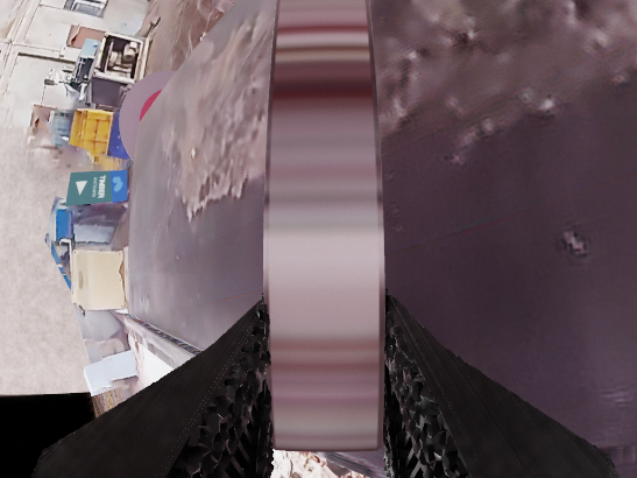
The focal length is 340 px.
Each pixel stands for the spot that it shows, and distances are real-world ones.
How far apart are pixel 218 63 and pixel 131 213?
11.19 inches

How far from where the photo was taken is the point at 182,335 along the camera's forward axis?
268 mm

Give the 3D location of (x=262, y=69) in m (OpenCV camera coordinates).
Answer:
(-0.036, -0.105, 0.193)

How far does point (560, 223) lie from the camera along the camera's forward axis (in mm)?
78

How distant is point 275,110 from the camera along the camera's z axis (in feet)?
0.28

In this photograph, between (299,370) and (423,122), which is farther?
(423,122)

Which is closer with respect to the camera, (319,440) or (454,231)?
(319,440)

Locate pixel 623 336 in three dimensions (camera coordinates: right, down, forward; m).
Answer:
(0.080, 0.027, 0.062)

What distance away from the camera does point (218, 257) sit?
0.718 feet

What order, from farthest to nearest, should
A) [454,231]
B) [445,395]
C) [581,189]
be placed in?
[454,231], [581,189], [445,395]

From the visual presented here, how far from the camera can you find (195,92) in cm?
27.8

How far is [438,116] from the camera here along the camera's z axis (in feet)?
0.35

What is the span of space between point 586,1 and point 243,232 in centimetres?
19.5

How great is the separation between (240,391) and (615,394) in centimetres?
9.5

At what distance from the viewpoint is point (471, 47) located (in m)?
0.10

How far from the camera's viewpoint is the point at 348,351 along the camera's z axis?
0.264 ft

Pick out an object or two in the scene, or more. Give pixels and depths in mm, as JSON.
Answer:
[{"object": "wood offcut", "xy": [316, 405], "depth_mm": 80}]

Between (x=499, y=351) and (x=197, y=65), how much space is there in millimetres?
325
